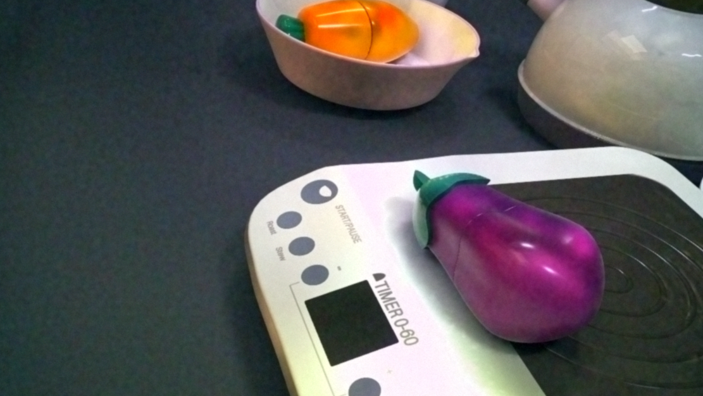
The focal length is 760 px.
In this image, the depth of the purple eggplant at pixel <541, 284> is roughly 19.9 cm.
For the point at <340, 370> versus the point at <622, 115>, the deeper object is the point at <622, 115>.
The point at <41, 127> is at a depth of 33.9 cm.
The image puts the point at <350, 159> at a depth of 35.2 cm.
The camera's distance to the point at <126, 310> comes out to 25.4 cm.
